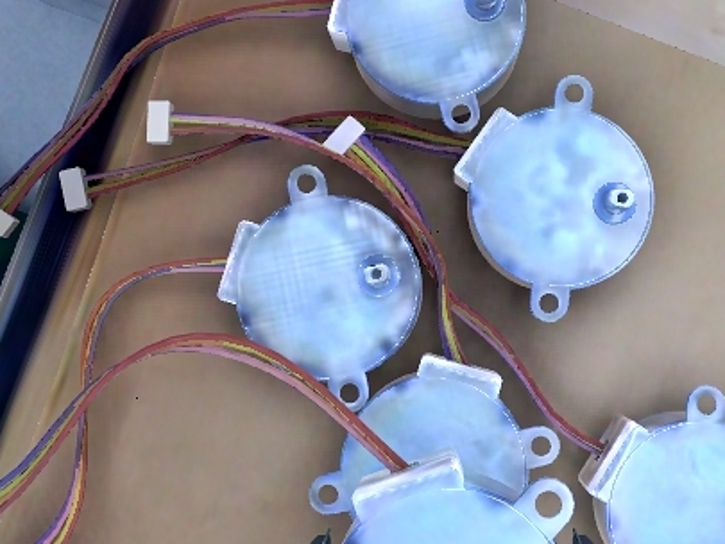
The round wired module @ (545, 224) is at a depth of 190 millimetres.
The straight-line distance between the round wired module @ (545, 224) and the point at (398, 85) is 41 millimetres.
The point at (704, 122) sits 205 millimetres from the camera.
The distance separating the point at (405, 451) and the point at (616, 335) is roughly 53 millimetres.
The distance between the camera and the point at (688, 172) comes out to 205 millimetres.
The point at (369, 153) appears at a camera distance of 205 millimetres.
